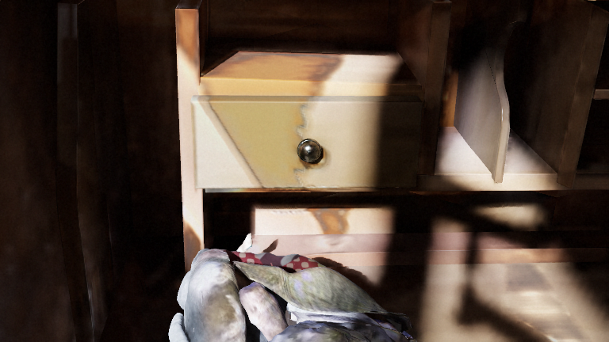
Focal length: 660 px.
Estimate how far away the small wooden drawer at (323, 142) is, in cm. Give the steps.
Physical size ≈ 19.9 cm
Endpoints: (192, 142), (419, 142)
Apparent size = 419 - 192 = 227 px
Depth = focal length · physical size / apparent size = 660 · 19.9 / 227 = 57.9 cm
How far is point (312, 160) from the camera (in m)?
0.563
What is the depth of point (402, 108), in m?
0.568
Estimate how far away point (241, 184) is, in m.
0.582
